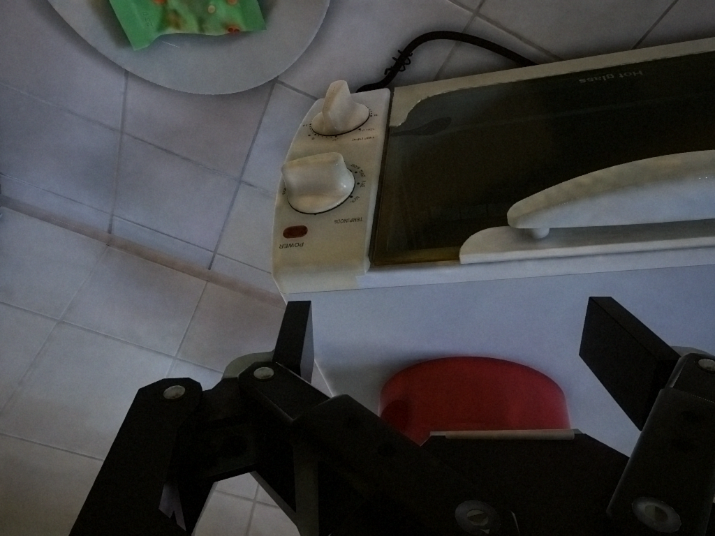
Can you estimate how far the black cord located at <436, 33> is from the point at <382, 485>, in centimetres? I get 34.5 centimetres.
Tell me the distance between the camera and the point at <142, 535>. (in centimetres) I'd estimate 7.3 centimetres.
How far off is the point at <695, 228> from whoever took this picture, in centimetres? Maybe 22.0 centimetres.
